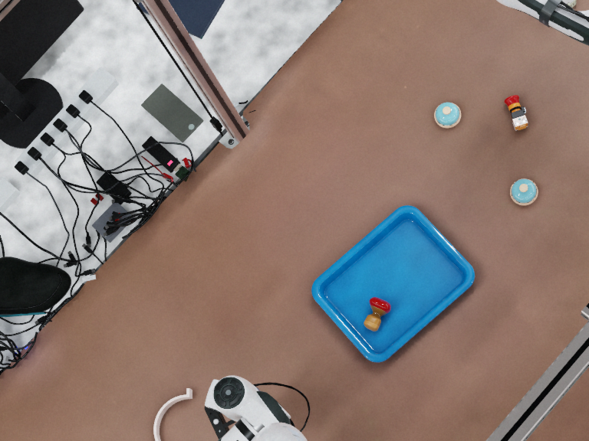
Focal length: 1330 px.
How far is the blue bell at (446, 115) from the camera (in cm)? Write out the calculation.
Actual span ≈ 6.6 cm
Edge pixels: (434, 115), (460, 115)
Apparent span = 460 - 434 = 26 px
Depth = focal length × actual span / apparent span = 1330 × 6.6 / 26 = 337.6 cm
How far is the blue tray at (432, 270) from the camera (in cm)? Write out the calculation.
Actual span ≈ 33.7 cm
Edge pixels: (340, 329), (445, 237)
Apparent span = √((445 - 340)² + (329 - 237)²) = 140 px
Depth = focal length × actual span / apparent span = 1330 × 33.7 / 140 = 320.2 cm
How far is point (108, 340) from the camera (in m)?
3.33
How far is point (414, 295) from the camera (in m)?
3.21
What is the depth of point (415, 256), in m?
3.24
